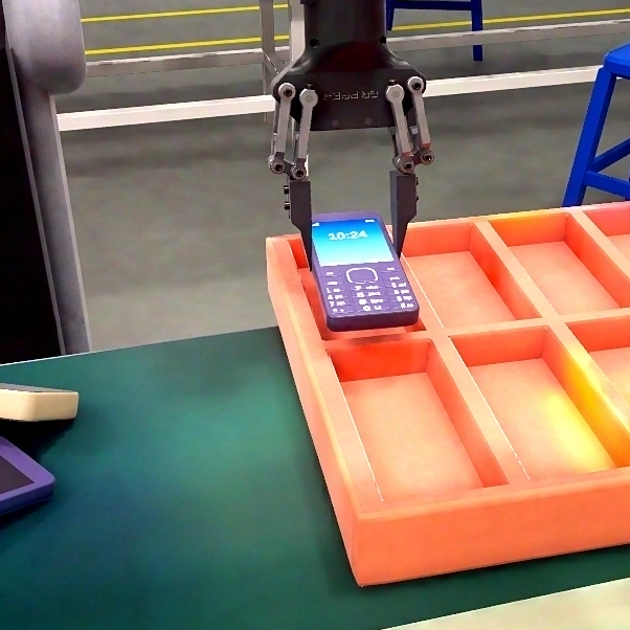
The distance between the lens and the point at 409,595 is 51.4 cm.
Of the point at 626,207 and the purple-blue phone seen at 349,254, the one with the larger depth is the point at 626,207.
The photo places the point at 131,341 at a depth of 210.5 cm.
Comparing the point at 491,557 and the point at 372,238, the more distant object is the point at 372,238.
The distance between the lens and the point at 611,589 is 50.6 cm.
